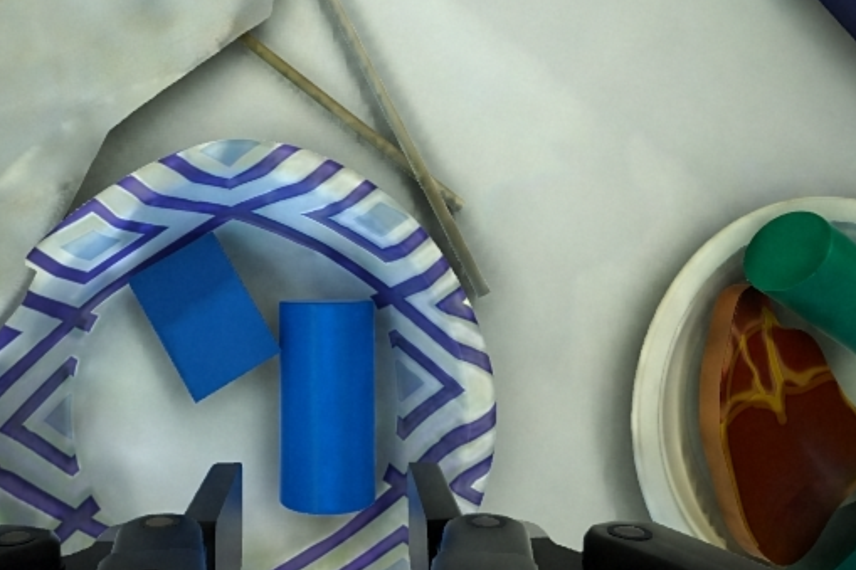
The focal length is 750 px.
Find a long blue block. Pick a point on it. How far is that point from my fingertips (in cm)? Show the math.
Where the fingertips would meet: at (326, 515), depth ≈ 15.2 cm
Long blue block: at (333, 343), depth ≈ 21.6 cm
Forward = object depth - fingertip depth = 21.6 - 15.2 = 6.4 cm
Right of the fingertips ≈ 0.1 cm
Down from the fingertips ≈ -2.5 cm
Distance = √(forward² + right² + down²) = √(6.4² + 0.1² + (-2.5)²) = 6.9 cm
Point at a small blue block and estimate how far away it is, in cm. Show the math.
Position in the image: (170, 290)
Edges: (169, 255), (238, 376)
Size in the image = √((238 - 169)² + (376 - 255)²) = 139 px
Real size ≈ 4.2 cm
Depth = focal length × real size / size in the image = 750 × 4.2 / 139 = 22.7 cm
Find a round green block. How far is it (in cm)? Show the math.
Position in the image: (813, 261)
Edges: (802, 319), (854, 242)
Size in the image = √((854 - 802)² + (319 - 242)²) = 93 px
Real size ≈ 2.9 cm
Depth = focal length × real size / size in the image = 750 × 2.9 / 93 = 23.4 cm
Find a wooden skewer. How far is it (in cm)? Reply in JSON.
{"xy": [328, 106], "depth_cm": 24.8}
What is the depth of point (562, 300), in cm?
26.0
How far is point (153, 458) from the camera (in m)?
0.235
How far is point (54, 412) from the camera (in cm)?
22.1
